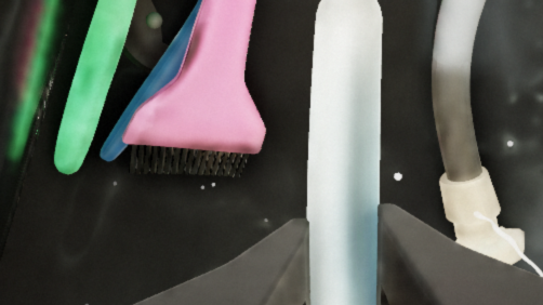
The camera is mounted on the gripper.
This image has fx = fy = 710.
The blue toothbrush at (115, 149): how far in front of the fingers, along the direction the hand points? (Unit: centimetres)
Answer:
18.1
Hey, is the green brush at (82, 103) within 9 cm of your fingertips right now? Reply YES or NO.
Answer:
NO
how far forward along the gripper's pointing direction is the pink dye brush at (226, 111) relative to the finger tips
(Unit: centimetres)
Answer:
18.9
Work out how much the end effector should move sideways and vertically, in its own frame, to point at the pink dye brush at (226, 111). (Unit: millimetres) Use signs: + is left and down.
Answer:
(+51, +53)
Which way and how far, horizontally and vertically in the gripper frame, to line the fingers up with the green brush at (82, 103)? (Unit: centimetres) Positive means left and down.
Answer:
(+10.7, +4.4)
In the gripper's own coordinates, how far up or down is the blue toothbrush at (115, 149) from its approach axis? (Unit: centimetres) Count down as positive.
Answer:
+6.7
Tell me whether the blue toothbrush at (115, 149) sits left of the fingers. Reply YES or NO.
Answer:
YES
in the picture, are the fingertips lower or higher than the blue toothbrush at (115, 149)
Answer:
lower
